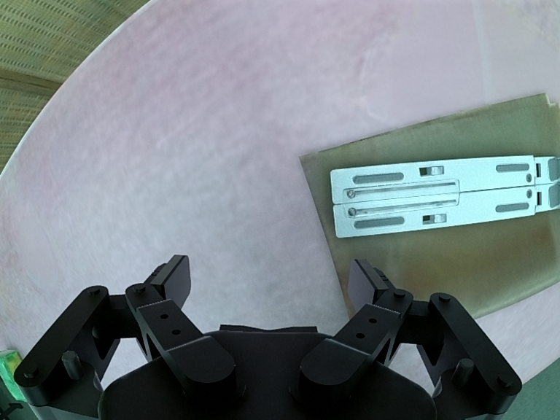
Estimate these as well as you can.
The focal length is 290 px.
Give me the side offset to the white folded laptop stand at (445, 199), measured from the fingertips. (Unit: cm) No need to be exact. Digits only. Positive means right.
16
In the wrist camera, up or down from the end effector centerline, how far is the surface at (321, 63)? (Unit: cm) No need to be exact. Digits only. Use signs: + is down.
-15
aligned with the surface at (308, 272) within 3 centimeters?
Nope
Give me the in-plane correction for aiming the gripper at the surface at (28, 192). (Unit: cm) No need to be exact. Digits only. Use signs: + is right and down.
(-39, -2)
